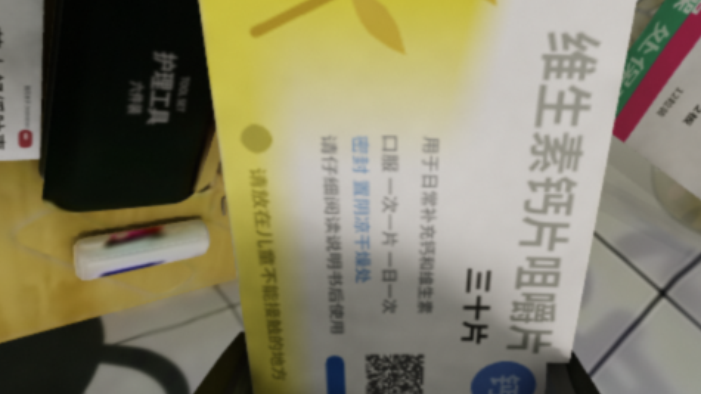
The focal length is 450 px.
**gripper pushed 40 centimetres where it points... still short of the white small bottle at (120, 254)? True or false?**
False

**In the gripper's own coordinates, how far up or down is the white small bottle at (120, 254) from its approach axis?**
Down by 10.6 centimetres

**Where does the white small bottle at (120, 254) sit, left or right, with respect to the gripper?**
Left

